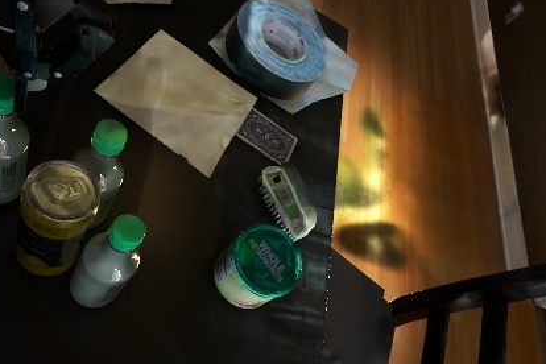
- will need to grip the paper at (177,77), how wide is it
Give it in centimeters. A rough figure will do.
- 16 cm.
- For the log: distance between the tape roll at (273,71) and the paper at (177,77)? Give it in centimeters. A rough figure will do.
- 14 cm.
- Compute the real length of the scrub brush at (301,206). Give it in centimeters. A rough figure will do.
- 11 cm.
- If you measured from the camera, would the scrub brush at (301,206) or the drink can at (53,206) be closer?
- The drink can.
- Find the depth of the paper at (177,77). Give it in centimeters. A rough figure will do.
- 65 cm.
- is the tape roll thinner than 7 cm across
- Nope.
